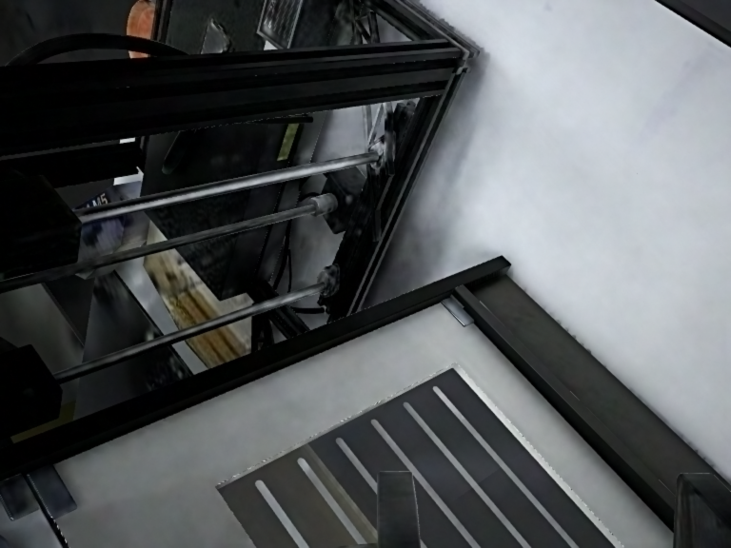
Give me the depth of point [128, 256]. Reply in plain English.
Point [128, 256] appears at a camera distance of 59 centimetres.
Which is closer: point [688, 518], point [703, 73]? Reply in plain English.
Of point [688, 518] and point [703, 73], the camera is closer to point [688, 518].
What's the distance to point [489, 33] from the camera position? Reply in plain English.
Looking through the camera, point [489, 33] is about 62 centimetres away.
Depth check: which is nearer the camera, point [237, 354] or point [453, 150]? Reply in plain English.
Of point [453, 150] and point [237, 354], the one nearer the lens is point [453, 150].
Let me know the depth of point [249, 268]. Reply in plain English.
The distance between the lens and point [249, 268] is 86 centimetres.
